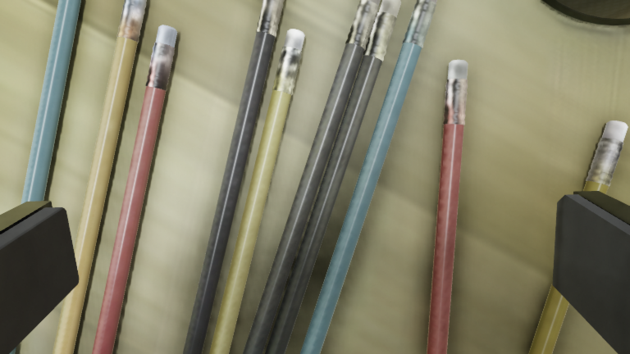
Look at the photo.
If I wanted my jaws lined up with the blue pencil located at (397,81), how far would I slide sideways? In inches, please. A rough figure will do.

Right 1 inch

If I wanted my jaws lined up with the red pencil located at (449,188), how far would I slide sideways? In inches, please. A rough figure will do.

Right 2 inches

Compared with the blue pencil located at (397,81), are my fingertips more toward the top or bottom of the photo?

Bottom

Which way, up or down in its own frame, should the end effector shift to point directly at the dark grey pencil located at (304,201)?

Down

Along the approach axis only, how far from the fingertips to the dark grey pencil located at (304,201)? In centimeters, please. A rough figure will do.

9 centimeters

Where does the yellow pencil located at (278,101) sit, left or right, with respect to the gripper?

Left

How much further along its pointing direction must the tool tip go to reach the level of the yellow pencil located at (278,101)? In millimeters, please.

95 millimeters

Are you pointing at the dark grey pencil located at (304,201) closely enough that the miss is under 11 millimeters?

No

